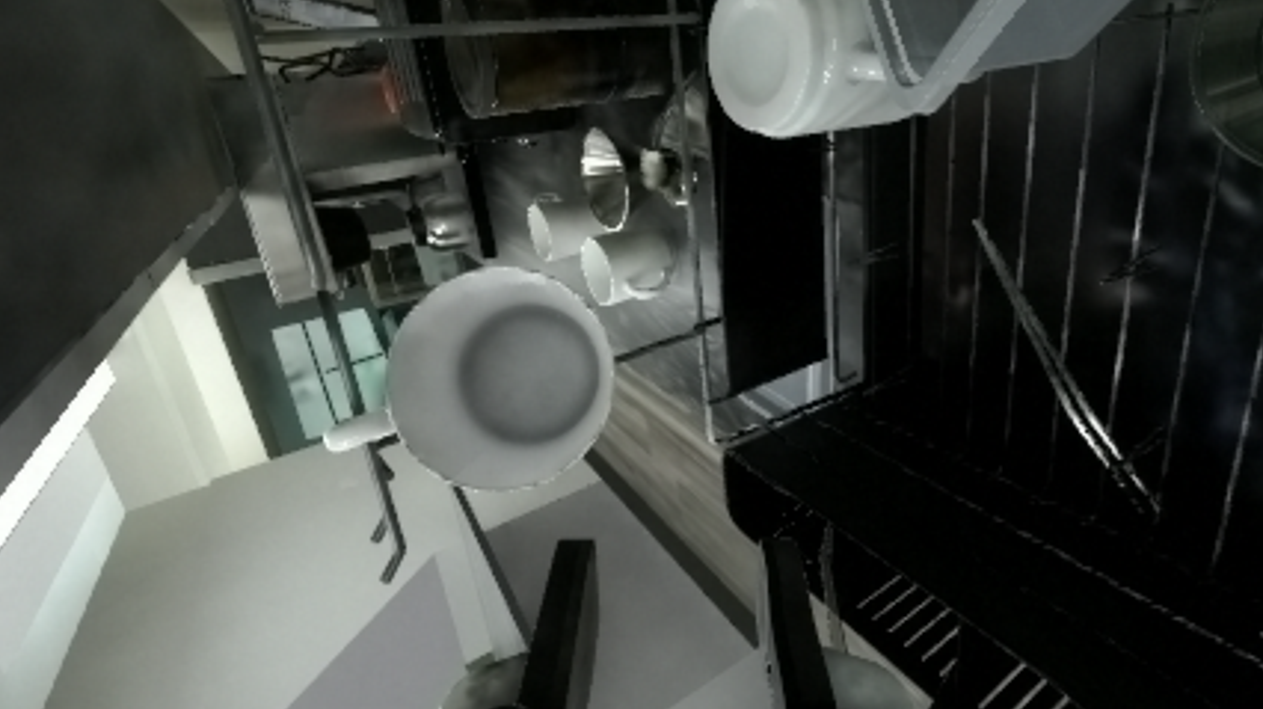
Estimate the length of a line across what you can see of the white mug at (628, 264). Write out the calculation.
Actual size: about 11.5 cm
Edge pixels: (584, 272), (678, 257)
Size in pixels = sqrt((678 - 584)^2 + (272 - 257)^2) = 95 px
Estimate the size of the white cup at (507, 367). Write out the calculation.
Actual size: about 7.6 cm
Edge pixels: (434, 474), (564, 285)
Size in pixels = sqrt((564 - 434)^2 + (474 - 285)^2) = 229 px
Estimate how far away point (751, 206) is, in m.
0.352
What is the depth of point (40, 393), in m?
0.256
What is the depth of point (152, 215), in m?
0.542
